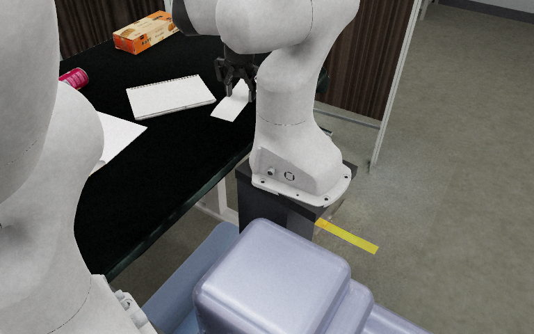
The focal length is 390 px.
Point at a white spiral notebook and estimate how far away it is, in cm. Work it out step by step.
Location: (160, 101)
Edge pixels: (130, 105), (207, 87)
Size in pixels = sqrt((207 - 130)^2 + (105 - 87)^2) = 79 px
Actual size ≈ 21.0 cm
Depth = focal length * actual size / size in pixels = 390 * 21.0 / 79 = 103.7 cm
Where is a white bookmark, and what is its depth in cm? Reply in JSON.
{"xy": [237, 101], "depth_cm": 105.8}
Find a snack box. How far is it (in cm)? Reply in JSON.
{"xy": [149, 36], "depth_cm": 126.4}
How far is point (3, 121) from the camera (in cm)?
15.0
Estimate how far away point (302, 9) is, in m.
0.579
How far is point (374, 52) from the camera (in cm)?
160.7
